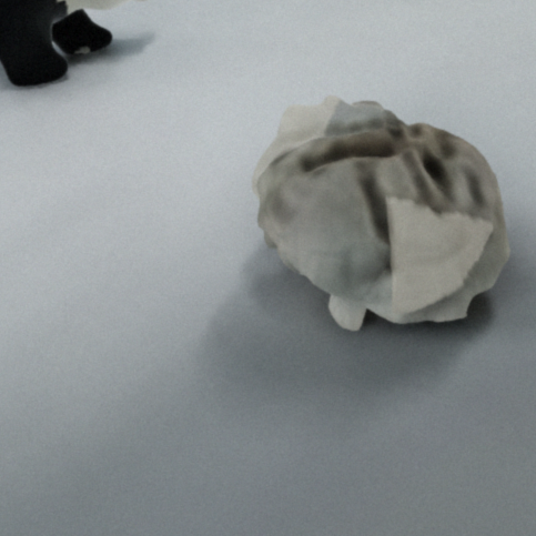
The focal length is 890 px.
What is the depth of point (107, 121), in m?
0.23
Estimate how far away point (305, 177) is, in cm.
14.2
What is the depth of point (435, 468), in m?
0.12
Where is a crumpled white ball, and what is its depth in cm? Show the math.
Location: (332, 184)
Endpoints: (257, 221), (501, 196)
Size in the image = √((501 − 257)² + (221 − 196)²) = 245 px
True size ≈ 4.0 cm
Depth = focal length × true size ÷ size in the image = 890 × 4.0 ÷ 245 = 14.5 cm
